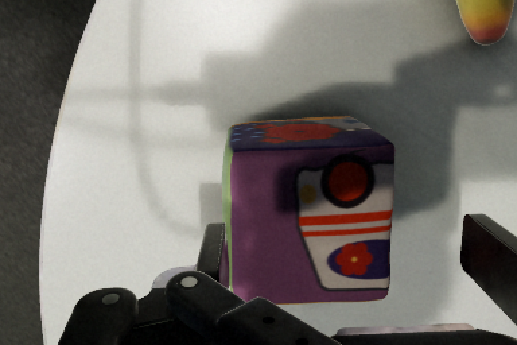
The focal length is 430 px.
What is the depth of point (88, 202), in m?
0.276
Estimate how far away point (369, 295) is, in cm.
20.2
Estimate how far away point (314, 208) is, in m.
0.189
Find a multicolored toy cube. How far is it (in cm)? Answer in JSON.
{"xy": [287, 244], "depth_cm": 19.3}
